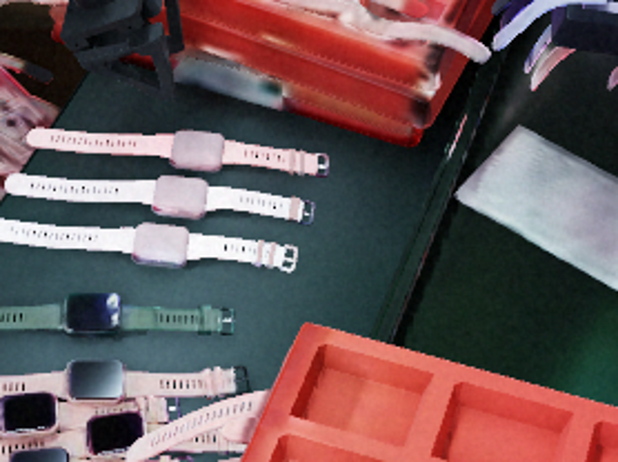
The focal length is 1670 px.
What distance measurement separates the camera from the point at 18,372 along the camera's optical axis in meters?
1.23

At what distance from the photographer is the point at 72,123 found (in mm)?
1400

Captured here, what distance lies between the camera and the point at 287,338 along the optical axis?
1270mm

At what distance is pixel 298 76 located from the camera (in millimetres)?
1359

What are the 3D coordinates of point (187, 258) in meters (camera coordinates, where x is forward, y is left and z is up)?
(1.313, 0.095, -0.022)

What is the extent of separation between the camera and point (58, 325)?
1252 mm

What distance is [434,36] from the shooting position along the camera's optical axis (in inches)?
52.30

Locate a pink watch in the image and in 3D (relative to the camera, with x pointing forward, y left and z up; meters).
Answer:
[132,427], at (1.183, 0.125, -0.140)

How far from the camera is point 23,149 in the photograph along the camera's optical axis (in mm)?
1890

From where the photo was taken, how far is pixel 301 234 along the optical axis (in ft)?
4.40
